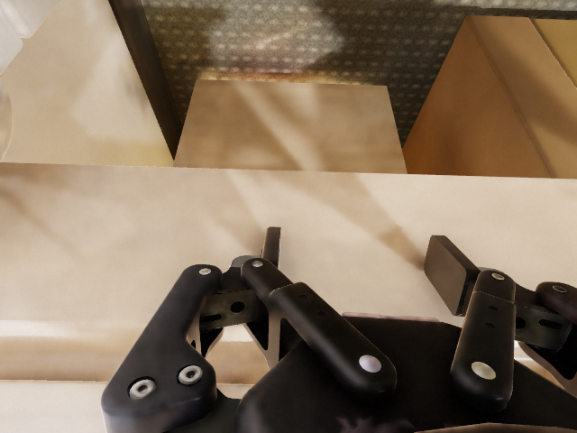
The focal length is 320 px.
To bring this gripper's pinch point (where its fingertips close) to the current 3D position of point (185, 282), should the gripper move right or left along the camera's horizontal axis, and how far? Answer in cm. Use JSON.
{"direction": "left", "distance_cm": 6.8}

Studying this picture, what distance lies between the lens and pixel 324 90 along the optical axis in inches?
25.27

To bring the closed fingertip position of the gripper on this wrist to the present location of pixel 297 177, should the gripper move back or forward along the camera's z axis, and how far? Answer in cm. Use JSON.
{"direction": "forward", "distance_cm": 2.5}

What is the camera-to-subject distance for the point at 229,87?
0.638 metres

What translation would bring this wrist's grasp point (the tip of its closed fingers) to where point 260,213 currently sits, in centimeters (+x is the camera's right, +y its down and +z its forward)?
(-5.0, -1.4, 1.0)

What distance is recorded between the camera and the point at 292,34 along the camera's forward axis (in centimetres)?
64.0

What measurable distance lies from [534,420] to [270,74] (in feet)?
2.444

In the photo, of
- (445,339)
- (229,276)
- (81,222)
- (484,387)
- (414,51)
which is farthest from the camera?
(414,51)

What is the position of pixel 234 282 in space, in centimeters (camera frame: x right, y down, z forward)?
(-1.9, 2.4, 11.6)

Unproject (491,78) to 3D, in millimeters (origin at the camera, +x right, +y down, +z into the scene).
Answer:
(287, -194, 453)

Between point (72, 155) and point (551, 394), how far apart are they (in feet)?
1.698

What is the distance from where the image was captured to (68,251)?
0.167 meters

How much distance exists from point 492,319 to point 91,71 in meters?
0.565

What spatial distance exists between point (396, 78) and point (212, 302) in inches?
29.22

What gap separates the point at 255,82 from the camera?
0.650 meters

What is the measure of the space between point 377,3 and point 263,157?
358 millimetres

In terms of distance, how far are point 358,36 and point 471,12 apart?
208 millimetres

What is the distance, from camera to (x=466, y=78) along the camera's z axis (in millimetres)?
516

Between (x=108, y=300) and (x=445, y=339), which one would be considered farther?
(x=108, y=300)

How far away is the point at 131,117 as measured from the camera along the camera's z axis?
23.25 inches

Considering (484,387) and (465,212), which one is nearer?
(484,387)

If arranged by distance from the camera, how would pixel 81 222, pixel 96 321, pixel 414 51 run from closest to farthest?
pixel 96 321
pixel 81 222
pixel 414 51

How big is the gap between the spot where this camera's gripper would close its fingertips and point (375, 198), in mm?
34

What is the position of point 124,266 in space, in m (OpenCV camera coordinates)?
(-0.083, 0.025, 0.163)

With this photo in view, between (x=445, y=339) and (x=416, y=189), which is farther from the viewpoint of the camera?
(x=416, y=189)

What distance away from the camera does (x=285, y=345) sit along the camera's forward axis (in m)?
0.100

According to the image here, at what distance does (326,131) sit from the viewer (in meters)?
0.580
